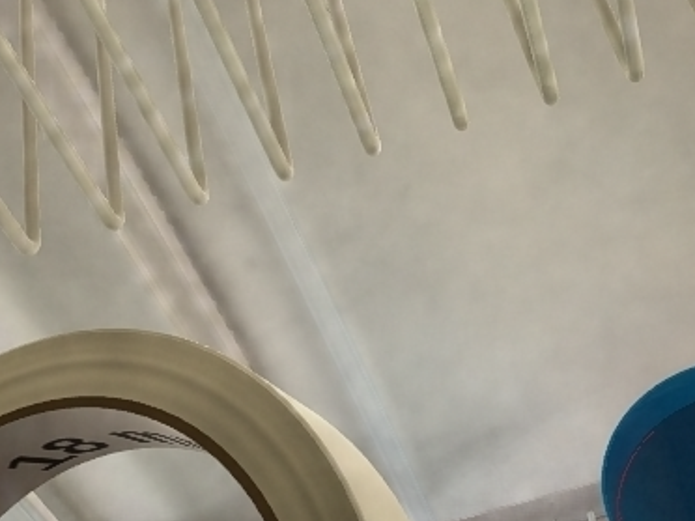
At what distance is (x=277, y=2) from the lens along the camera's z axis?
33.6 centimetres

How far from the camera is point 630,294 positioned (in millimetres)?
430

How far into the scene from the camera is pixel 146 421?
0.603 ft

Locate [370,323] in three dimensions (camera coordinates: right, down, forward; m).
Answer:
(0.007, 0.019, 0.425)

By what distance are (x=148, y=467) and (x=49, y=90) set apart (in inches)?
6.04

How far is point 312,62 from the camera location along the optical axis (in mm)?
350

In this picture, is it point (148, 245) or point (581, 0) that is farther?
point (148, 245)

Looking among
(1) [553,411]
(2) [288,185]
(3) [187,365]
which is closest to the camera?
(3) [187,365]

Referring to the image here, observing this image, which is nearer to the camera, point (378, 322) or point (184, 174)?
point (184, 174)

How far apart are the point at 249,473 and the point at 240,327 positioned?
259 mm

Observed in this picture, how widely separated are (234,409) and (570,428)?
1.049 ft

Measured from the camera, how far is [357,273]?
0.408 m

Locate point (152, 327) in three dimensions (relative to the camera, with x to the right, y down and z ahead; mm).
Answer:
(-55, 19, 409)

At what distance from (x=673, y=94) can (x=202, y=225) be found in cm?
13.0

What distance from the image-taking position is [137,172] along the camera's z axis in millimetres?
377

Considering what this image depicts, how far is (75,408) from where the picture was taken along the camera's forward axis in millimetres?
186

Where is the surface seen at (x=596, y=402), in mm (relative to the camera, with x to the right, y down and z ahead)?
(82, 47, 469)

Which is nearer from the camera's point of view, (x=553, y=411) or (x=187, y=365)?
(x=187, y=365)

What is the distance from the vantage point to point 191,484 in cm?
46.8

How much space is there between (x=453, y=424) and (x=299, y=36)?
6.70 inches

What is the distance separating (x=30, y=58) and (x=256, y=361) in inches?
8.11

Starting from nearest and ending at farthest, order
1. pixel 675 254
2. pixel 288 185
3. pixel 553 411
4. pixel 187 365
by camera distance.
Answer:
pixel 187 365 < pixel 288 185 < pixel 675 254 < pixel 553 411

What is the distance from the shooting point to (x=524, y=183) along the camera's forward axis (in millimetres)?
390
